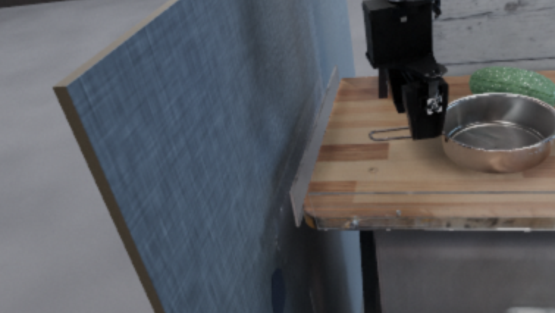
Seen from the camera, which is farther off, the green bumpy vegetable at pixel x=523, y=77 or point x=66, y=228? Point x=66, y=228 sits farther back.
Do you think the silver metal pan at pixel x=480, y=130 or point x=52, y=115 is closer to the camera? The silver metal pan at pixel x=480, y=130 is closer.
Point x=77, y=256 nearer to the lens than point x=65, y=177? yes
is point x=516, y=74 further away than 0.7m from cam no
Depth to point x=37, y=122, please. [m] Somewhere near 2.01m.
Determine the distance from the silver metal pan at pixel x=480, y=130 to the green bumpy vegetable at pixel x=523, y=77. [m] Just about 0.06m.
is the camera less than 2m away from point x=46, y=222 yes
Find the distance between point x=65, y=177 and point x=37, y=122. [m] That's roughly 0.52m.
